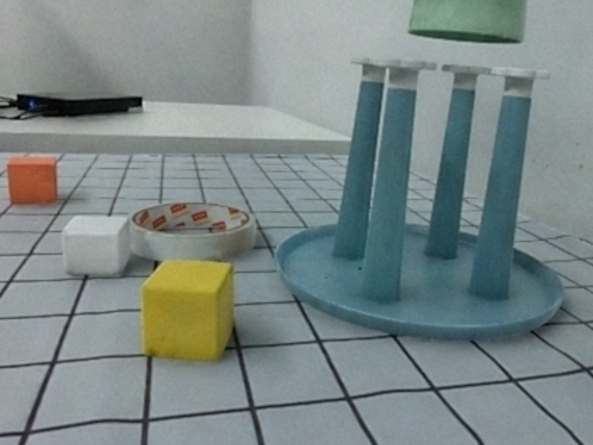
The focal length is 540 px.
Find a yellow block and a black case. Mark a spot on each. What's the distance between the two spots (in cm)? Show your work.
Yellow block: pixel (171, 294), depth: about 23.1 cm
Black case: pixel (58, 101), depth: about 89.1 cm
Difference in the image plane: about 44.8 cm
Depth difference = 89.1 - 23.1 = 66.0 cm
Straight-line distance = sqrt(difference in the image plane^2 + depth difference^2) = sqrt(44.8^2 + 66.0^2) = 79.8 cm
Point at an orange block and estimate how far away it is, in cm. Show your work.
Position in the image: (32, 177)
Edges: (32, 156), (32, 203)
Size in pixels = 203 - 156 = 47 px
Actual size: about 4.1 cm
Depth = focal length * actual size / size in pixels = 540 * 4.1 / 47 = 47.1 cm
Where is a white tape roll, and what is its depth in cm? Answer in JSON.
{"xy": [158, 248], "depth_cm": 34.9}
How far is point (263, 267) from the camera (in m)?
0.353
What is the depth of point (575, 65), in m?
0.477
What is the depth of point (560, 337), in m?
0.287
